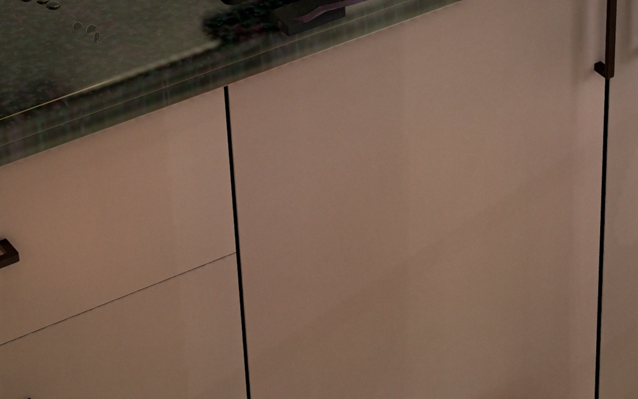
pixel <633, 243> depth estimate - 2.9 m
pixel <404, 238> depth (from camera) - 2.7 m
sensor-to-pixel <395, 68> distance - 2.5 m
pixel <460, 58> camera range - 2.6 m
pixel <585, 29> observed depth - 2.7 m
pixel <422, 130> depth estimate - 2.6 m
